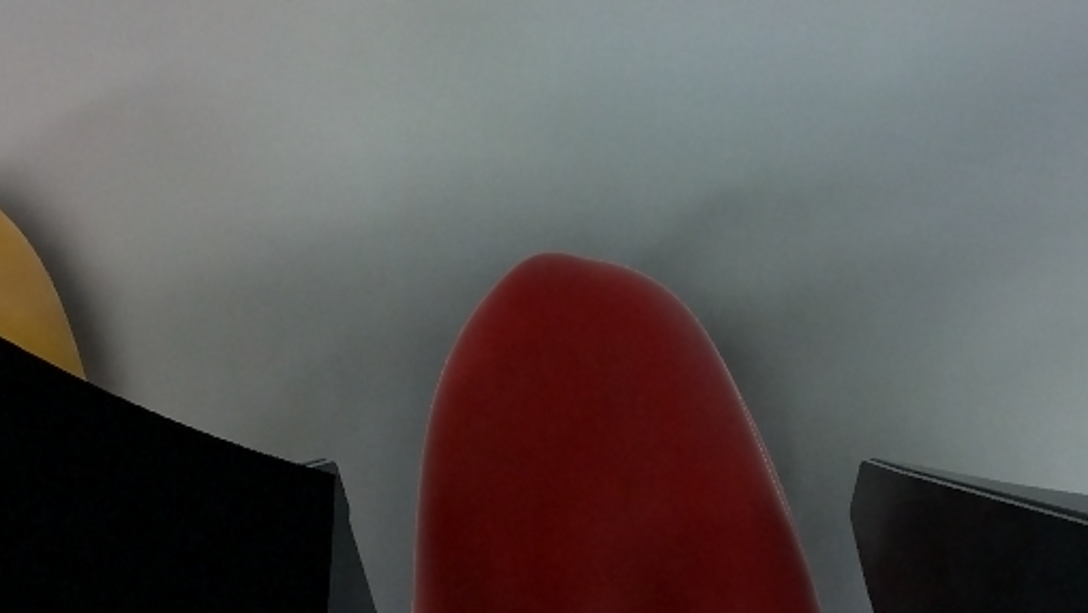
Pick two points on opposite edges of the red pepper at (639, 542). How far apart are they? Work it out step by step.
Actual span: about 5.3 cm
Opposite edges: (415, 542), (800, 542)
Apparent span = 800 - 415 = 385 px
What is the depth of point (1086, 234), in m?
0.16
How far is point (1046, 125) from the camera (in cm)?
15.9
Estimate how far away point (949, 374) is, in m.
0.16
